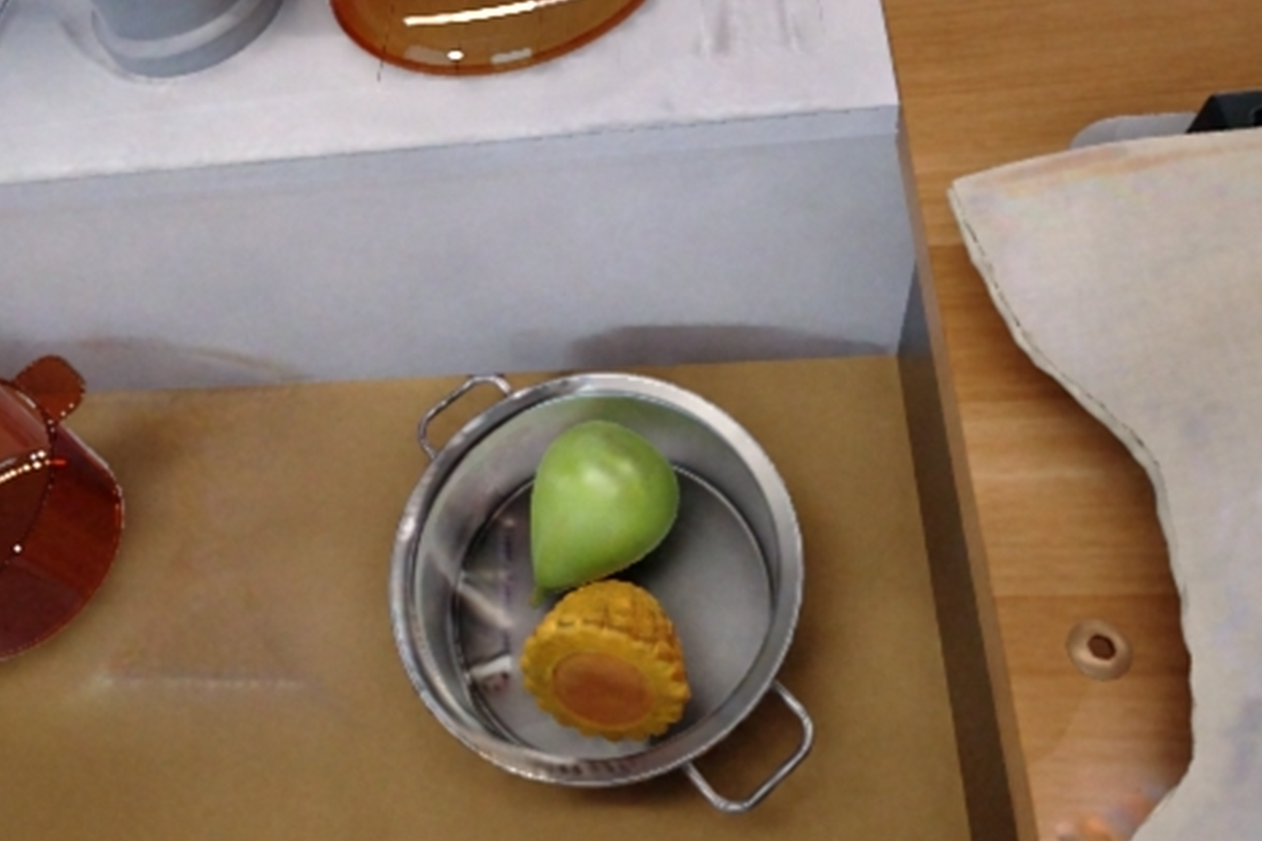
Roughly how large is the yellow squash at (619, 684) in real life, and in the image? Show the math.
True size ≈ 3.7 cm
Edges: (561, 603), (655, 735)
Apparent size = √((655 − 561)² + (735 − 603)²) = 162 px
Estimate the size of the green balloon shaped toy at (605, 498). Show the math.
True size ≈ 3.6 cm
Edges: (603, 576), (607, 423)
Apparent size = √((607 − 603)² + (576 − 423)²) = 153 px
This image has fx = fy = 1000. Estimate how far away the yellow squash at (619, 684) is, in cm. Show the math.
Depth = focal length × true size / apparent size = 1000 × 3.7 / 162 = 22.8 cm
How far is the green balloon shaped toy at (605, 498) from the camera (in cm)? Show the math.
Depth = focal length × true size / apparent size = 1000 × 3.6 / 153 = 23.5 cm
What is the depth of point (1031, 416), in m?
0.158
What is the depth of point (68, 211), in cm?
23.9
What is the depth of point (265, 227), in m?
0.241
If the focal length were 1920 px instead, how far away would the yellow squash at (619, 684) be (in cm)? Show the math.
Depth = focal length × true size / apparent size = 1920 × 3.7 / 162 = 43.9 cm
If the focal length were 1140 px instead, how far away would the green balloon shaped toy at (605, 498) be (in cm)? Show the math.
Depth = focal length × true size / apparent size = 1140 × 3.6 / 153 = 26.8 cm
